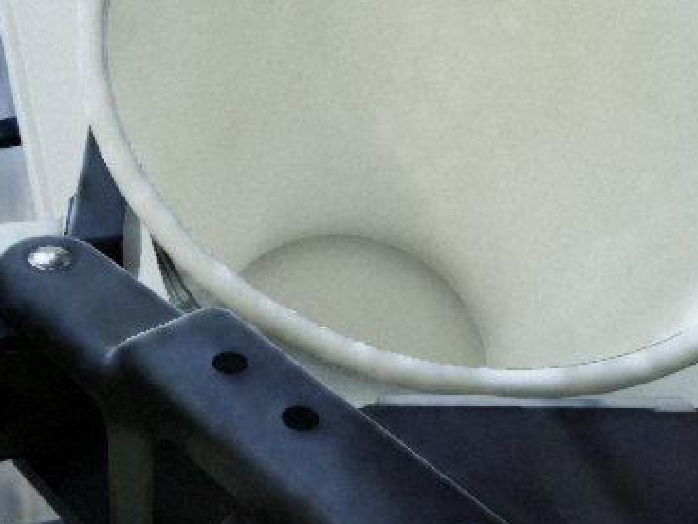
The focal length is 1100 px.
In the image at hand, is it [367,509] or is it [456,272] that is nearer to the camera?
[367,509]

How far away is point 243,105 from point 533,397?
93 millimetres

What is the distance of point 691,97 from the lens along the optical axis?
158 mm

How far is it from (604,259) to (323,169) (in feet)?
0.194

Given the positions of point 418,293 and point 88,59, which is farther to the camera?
point 418,293

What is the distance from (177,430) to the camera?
0.293 ft

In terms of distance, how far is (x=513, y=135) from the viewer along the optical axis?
0.638 feet

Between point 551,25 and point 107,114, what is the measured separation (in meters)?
0.085

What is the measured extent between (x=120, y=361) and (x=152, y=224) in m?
0.021

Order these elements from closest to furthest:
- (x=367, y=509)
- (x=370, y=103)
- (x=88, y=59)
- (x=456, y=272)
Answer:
(x=367, y=509), (x=88, y=59), (x=370, y=103), (x=456, y=272)

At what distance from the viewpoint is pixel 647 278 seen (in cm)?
16.4

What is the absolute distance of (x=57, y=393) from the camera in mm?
113

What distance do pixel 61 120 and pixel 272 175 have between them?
65 millimetres

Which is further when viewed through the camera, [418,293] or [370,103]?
[418,293]

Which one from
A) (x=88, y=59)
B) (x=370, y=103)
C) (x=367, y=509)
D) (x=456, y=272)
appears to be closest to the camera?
(x=367, y=509)

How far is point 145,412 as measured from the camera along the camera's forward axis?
0.304 feet

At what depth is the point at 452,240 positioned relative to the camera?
224 mm

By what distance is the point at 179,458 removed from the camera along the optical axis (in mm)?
97

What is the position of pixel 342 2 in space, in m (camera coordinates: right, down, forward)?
(-0.001, -0.042, 0.177)

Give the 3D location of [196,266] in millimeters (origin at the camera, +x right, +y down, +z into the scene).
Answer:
(-15, 0, 109)

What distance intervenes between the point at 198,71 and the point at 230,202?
4.2 cm

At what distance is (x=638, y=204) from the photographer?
0.563 ft

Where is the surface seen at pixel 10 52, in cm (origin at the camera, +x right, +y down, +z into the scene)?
(-8.0, -4.9, 25.2)
